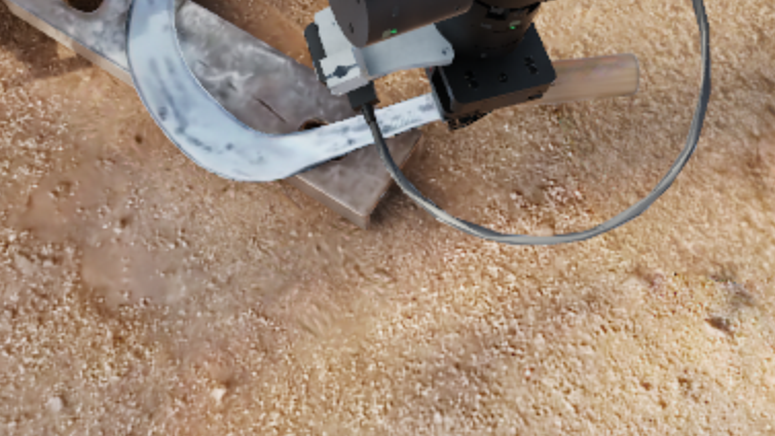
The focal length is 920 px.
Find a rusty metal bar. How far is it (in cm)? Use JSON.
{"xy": [223, 48], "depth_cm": 68.8}
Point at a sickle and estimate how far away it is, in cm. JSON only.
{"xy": [153, 3], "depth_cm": 70.0}
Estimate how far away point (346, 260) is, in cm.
66.7
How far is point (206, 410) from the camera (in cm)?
63.7
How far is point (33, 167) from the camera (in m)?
0.703
